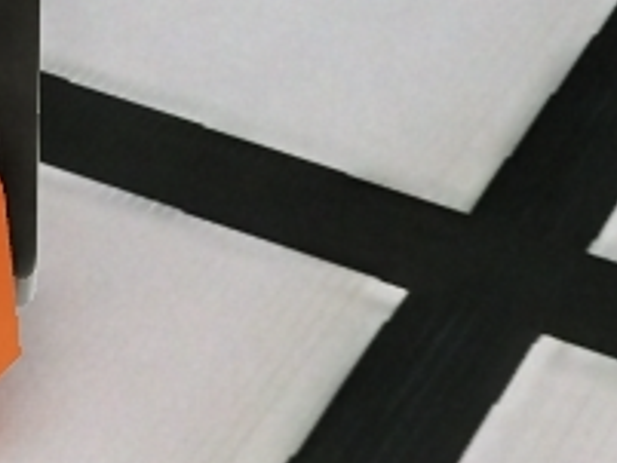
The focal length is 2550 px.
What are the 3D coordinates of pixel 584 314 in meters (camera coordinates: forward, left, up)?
(0.264, -0.028, -0.009)

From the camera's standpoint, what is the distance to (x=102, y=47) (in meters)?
0.295

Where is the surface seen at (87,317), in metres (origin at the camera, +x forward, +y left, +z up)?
(0.261, 0.023, -0.009)

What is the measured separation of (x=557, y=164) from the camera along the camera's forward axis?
282 millimetres

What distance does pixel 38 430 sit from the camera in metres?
0.248

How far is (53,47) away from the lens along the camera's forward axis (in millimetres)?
295

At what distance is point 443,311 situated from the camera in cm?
26.3

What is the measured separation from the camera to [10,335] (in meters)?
0.235

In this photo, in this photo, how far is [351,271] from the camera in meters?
0.268

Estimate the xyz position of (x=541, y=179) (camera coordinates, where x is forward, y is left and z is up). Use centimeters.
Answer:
(28.0, -2.5, 0.6)

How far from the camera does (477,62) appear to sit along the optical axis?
295 millimetres

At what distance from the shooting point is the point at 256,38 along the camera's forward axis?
29.8 cm
